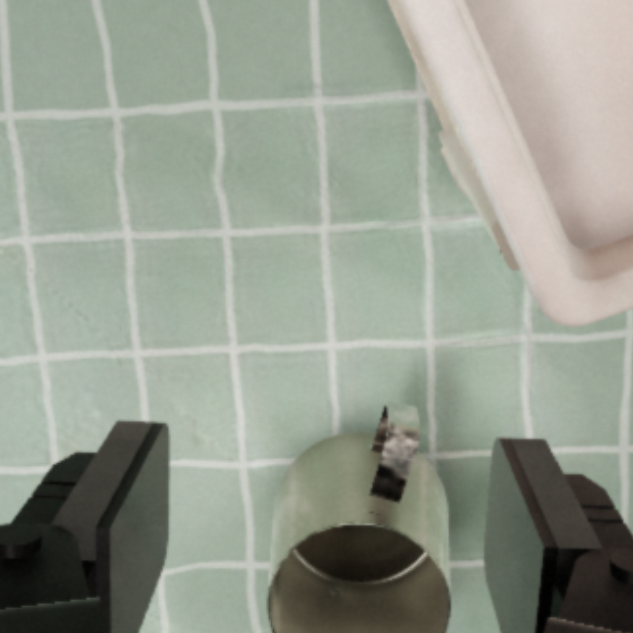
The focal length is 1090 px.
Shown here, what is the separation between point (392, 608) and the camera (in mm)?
431

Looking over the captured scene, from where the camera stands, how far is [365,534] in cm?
44.9

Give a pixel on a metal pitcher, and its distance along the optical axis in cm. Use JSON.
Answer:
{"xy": [369, 547], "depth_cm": 45.1}

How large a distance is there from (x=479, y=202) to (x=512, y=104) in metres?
0.040

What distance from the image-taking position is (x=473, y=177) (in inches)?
11.23

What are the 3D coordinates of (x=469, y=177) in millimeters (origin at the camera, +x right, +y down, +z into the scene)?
(41, -37, 288)

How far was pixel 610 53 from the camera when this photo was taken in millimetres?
216

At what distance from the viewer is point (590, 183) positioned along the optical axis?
0.222 m

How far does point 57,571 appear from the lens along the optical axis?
0.354 ft

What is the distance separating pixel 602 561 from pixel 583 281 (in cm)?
9.9

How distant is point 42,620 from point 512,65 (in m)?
0.160

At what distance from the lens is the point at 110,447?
0.142m

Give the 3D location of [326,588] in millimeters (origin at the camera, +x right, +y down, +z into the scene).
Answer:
(4, 112, 448)

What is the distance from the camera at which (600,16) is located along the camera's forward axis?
0.214 metres
